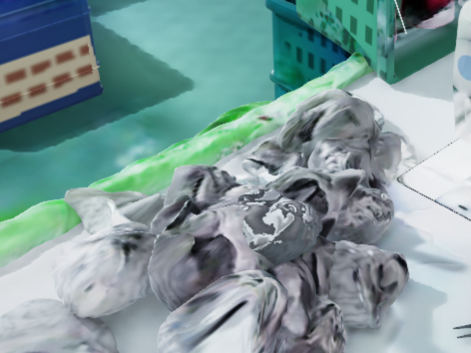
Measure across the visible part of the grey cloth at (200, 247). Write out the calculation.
Actual span ≈ 9.0 cm
Edge pixels: (148, 268), (242, 231)
Span in pixels = √((242 - 148)² + (268 - 231)²) = 101 px
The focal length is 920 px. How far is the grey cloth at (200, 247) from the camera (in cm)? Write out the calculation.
Distance = focal length · actual span / span in pixels = 920 · 9.0 / 101 = 82.0 cm
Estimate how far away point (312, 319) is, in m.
0.822
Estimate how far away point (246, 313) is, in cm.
77.2
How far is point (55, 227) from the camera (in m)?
0.986
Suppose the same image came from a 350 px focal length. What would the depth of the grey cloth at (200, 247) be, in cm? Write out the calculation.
Distance = focal length · actual span / span in pixels = 350 · 9.0 / 101 = 31.2 cm
